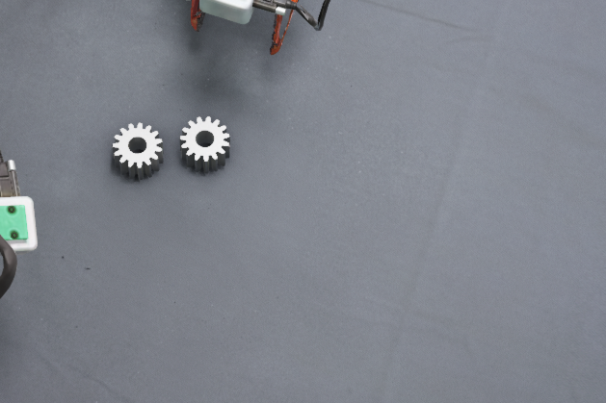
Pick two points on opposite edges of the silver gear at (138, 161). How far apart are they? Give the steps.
True span ≈ 4.3 cm
Endpoints: (135, 129), (140, 179)
Apparent span = √((140 - 135)² + (179 - 129)²) = 50 px
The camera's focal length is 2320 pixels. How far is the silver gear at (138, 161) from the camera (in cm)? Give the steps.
Depth = focal length × true span / apparent span = 2320 × 4.3 / 50 = 199.5 cm
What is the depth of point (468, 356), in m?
1.910
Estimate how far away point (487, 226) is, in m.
1.955
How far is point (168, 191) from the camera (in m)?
1.955
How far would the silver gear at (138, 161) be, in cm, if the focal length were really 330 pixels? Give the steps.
Depth = focal length × true span / apparent span = 330 × 4.3 / 50 = 28.4 cm
